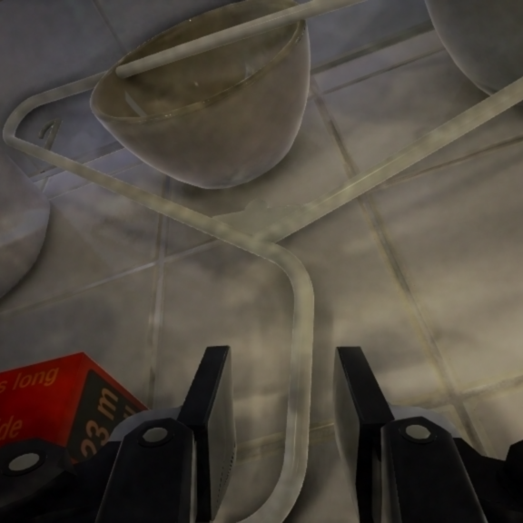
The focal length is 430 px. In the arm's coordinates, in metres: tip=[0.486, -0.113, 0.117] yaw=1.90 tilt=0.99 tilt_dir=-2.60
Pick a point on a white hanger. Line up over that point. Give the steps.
White hanger: at (256, 237)
Spot straight below the gripper: (305, 413)
Offset right in the picture ≈ -0.012 m
Offset up in the picture ≈ 0.064 m
Picture right, in the arm's axes = (cos(yaw), sin(yaw)) = (cos(1.90), sin(1.90)) = (-0.323, 0.946)
Picture up, in the arm's axes = (-sin(yaw), cos(yaw)) = (-0.946, -0.323)
Move = offset right * picture right + offset up * picture up = -0.012 * (-0.323, 0.946) + 0.064 * (-0.946, -0.323) = (-0.057, -0.032) m
New position = tip + move = (0.486, -0.113) + (-0.057, -0.032) = (0.429, -0.145) m
Distance to move = sqrt((-0.057)^2 + (-0.032)^2) = 0.065 m
Lined up to begin with (within 0.02 m)? 0.065 >= 0.02, so no
